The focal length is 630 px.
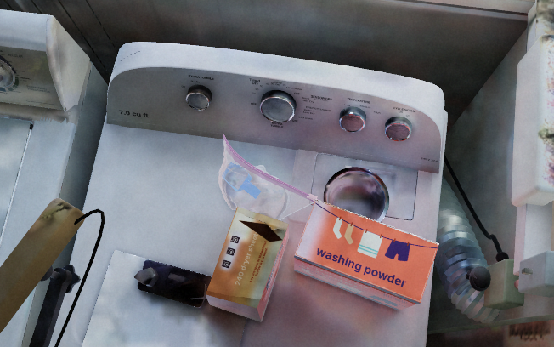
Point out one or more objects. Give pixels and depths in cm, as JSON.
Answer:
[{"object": "dryer knob", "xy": [195, 99], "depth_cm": 122.4}, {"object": "black holder", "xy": [194, 290], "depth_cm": 119.4}, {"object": "clear plastic bag", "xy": [240, 190], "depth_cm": 123.0}, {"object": "orange box", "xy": [347, 245], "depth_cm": 104.3}]

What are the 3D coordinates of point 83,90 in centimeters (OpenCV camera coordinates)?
(-42.9, -18.4, 138.0)

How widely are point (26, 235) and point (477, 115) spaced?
1.254 metres

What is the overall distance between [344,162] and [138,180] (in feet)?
1.419

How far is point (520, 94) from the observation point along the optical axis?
115.8cm

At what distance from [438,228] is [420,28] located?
44.8cm

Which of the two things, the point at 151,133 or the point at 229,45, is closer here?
the point at 151,133

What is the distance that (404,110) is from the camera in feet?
3.890

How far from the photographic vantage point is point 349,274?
103.1 centimetres

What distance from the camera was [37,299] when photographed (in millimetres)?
1287

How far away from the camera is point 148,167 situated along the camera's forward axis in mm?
1315

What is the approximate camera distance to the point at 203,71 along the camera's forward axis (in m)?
1.198

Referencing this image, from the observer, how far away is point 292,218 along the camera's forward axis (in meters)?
1.276

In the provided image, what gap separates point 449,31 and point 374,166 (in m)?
0.370

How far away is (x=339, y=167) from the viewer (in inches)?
51.23

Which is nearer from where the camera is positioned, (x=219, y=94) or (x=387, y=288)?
(x=387, y=288)

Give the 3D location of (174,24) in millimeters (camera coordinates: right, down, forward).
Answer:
(-258, -376, 1572)
